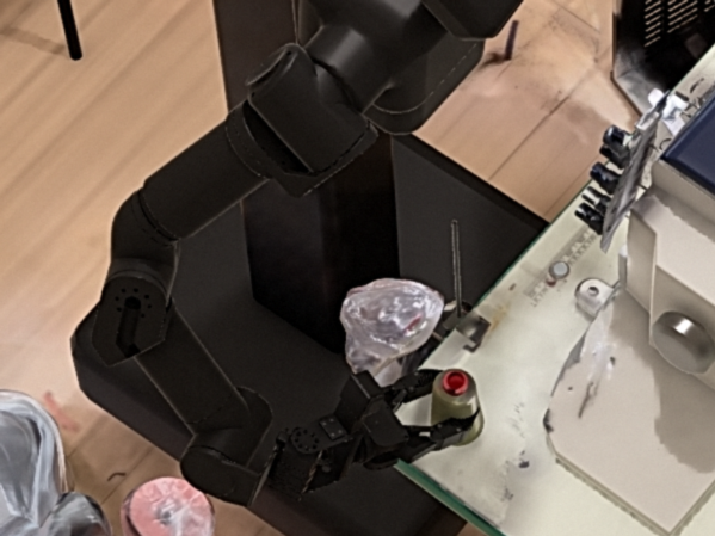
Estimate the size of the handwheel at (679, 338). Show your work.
Actual size ≈ 8.6 cm
Edges: (657, 320), (711, 365)
Apparent size = √((711 − 657)² + (365 − 320)²) = 70 px
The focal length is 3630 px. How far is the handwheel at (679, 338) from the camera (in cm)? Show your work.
Depth = focal length × actual size / apparent size = 3630 × 8.6 / 70 = 446.0 cm
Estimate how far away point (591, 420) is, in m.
4.56
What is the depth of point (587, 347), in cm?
460.7
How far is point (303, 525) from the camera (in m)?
5.06
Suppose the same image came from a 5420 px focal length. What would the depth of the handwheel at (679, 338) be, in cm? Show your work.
Depth = focal length × actual size / apparent size = 5420 × 8.6 / 70 = 665.9 cm
